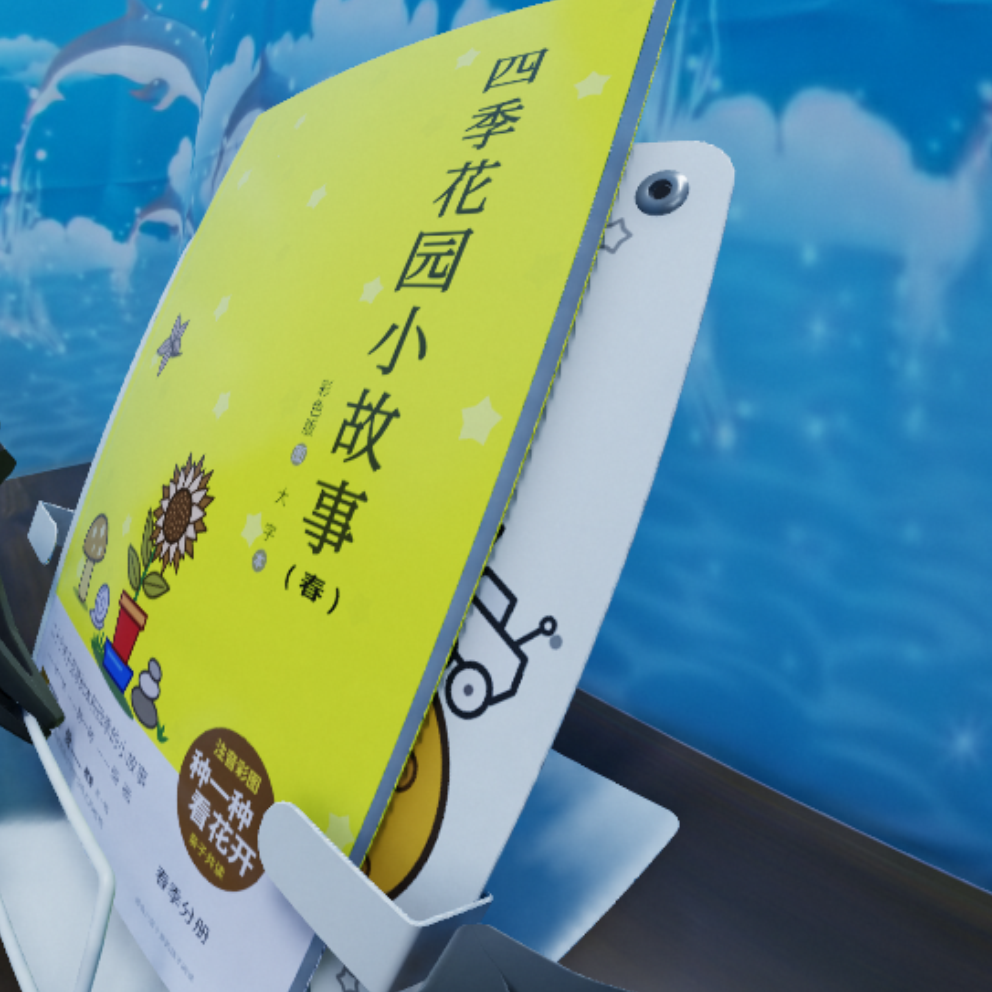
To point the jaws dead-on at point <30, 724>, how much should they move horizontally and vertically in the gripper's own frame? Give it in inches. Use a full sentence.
The sideways and vertical offset from the gripper's axis to point <30, 724> is 4.2 in to the left and 0.5 in up.
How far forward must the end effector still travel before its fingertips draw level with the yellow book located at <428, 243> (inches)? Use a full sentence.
In the pointing direction, the distance still to close between the jaws and the yellow book located at <428, 243> is 1.2 in.
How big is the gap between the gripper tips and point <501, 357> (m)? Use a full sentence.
From the end effector fingertips to point <501, 357> it is 0.089 m.
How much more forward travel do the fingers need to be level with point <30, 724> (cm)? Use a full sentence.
Measured along the approach axis, the fingertips are short of point <30, 724> by 6.5 cm.
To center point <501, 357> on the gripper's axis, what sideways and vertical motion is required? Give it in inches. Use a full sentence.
To center point <501, 357> on the tool axis, the gripper moves 0.2 in to the right and 3.4 in up.
